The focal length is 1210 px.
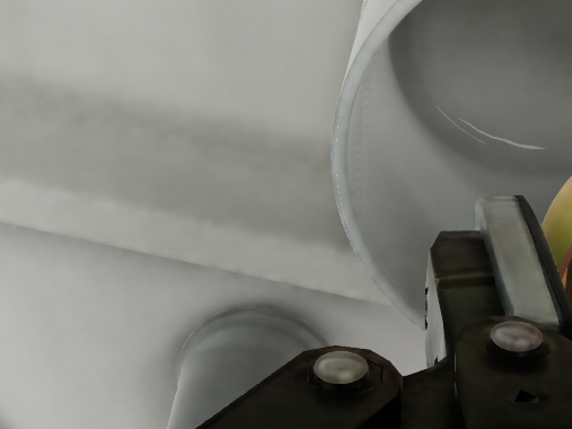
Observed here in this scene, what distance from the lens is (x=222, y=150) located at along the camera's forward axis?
1.004 feet

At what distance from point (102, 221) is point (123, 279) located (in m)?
0.047

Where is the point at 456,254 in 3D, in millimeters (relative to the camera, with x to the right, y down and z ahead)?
(22, 5, 154)

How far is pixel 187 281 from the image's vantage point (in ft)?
1.093

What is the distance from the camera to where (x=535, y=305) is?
0.134 metres

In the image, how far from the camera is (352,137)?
0.691ft

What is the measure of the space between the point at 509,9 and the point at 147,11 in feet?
0.289

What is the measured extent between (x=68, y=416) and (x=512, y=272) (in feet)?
0.782

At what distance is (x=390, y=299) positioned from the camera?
0.699 feet

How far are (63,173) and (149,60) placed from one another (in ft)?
0.117

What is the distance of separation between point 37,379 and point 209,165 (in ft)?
0.309

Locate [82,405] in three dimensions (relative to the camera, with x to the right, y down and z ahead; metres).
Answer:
(-0.058, 0.055, 0.355)

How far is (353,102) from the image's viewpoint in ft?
0.653

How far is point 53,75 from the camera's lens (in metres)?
0.307

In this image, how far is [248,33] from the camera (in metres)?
0.296

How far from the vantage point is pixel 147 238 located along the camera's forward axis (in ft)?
0.957

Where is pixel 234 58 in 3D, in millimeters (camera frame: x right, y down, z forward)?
(-13, -39, 299)
